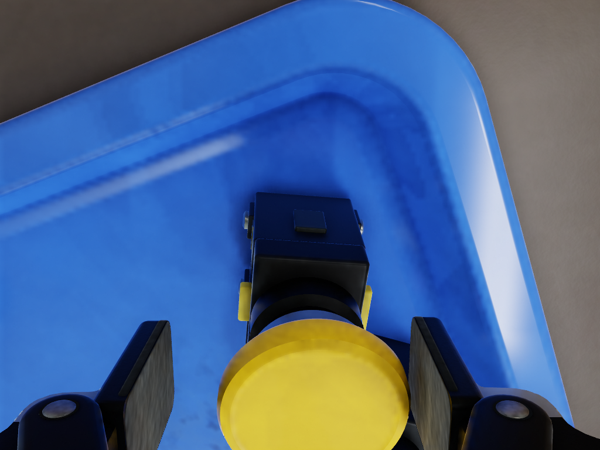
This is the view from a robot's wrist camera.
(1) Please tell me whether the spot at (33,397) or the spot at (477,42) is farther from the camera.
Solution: The spot at (33,397).
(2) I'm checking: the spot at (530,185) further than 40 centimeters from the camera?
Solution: No.
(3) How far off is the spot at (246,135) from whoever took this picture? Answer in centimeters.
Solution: About 17.7 centimeters.
